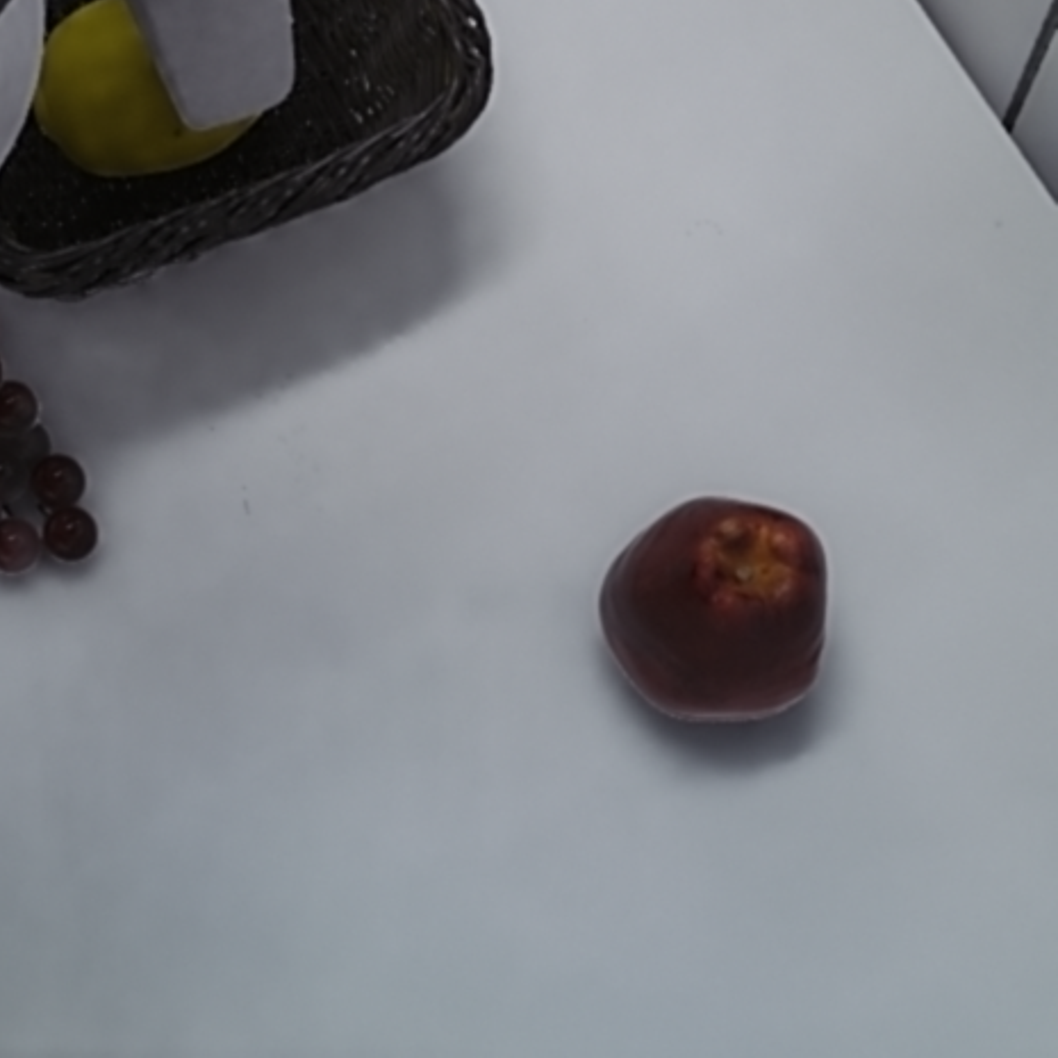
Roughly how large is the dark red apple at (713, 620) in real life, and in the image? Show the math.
True span ~ 7.6 cm
Edges: (713, 496), (713, 720)
Span in the image = 720 - 496 = 224 px
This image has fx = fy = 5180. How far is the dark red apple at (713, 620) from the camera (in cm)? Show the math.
Distance from the camera = focal length * true span / span in the image = 5180 * 7.6 / 224 = 175.8 cm
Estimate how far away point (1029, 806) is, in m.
1.732
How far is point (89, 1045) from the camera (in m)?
1.701
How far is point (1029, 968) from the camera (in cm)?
171.2
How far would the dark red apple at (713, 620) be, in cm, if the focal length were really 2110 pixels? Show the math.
Distance from the camera = focal length * true span / span in the image = 2110 * 7.6 / 224 = 71.6 cm
